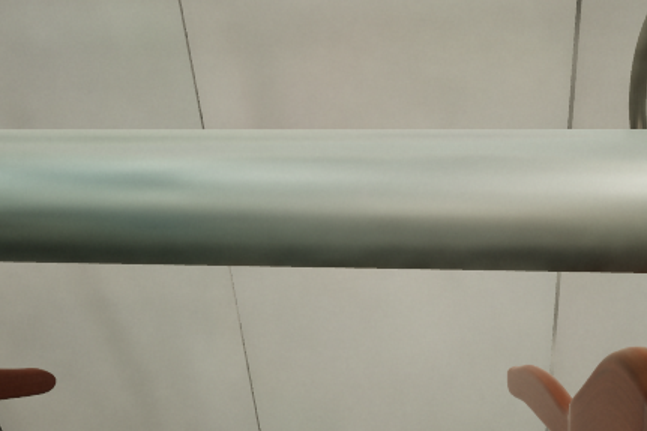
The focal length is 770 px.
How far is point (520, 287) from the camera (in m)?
0.903
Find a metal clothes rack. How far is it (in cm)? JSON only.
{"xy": [323, 179], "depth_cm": 13.2}
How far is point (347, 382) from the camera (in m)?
1.051
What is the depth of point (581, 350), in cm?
94.3
